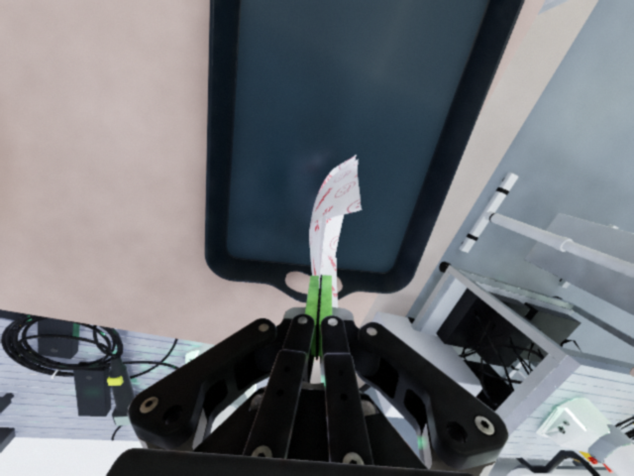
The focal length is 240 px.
[request] Is point (534,89) more distant from the camera than 200 cm? Write 1 for yes and 0 for no.
[reply] 0
[request] Is the white printed paper at (334,191) more distant from the camera than 10 cm? Write 1 for yes and 0 for no.
[reply] 1
[request] Is point (199,378) more distant from the camera than 19 cm? Write 1 for yes and 0 for no.
[reply] 0
